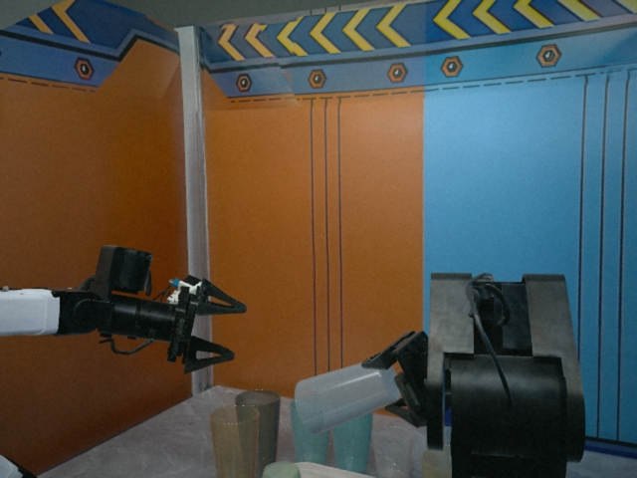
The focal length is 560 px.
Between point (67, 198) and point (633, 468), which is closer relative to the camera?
point (633, 468)

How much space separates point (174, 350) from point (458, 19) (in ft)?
2.934

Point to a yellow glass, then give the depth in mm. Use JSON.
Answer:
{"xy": [227, 424], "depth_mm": 912}

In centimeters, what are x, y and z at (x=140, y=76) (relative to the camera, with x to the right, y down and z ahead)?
(-41.9, -38.4, 132.4)

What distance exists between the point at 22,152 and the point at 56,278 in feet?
0.840

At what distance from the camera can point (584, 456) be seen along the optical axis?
1.086 m

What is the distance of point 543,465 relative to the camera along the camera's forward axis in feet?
1.102

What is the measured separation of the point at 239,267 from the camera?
1.481m

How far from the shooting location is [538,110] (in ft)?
3.723

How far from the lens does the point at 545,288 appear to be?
37.8 cm

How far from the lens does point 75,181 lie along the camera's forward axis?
1.172m

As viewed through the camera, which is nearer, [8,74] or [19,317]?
[19,317]

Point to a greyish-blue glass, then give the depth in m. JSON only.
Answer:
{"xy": [320, 397], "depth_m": 0.808}

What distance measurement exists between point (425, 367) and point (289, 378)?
0.801 metres

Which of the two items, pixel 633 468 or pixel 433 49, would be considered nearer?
pixel 633 468

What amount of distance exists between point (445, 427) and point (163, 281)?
0.757 metres

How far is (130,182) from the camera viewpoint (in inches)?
51.10

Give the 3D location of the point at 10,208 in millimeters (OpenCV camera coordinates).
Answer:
(-579, -57, 1056)

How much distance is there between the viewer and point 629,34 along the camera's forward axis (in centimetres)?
105.4

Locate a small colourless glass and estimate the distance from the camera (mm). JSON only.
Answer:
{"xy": [388, 439], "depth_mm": 1036}
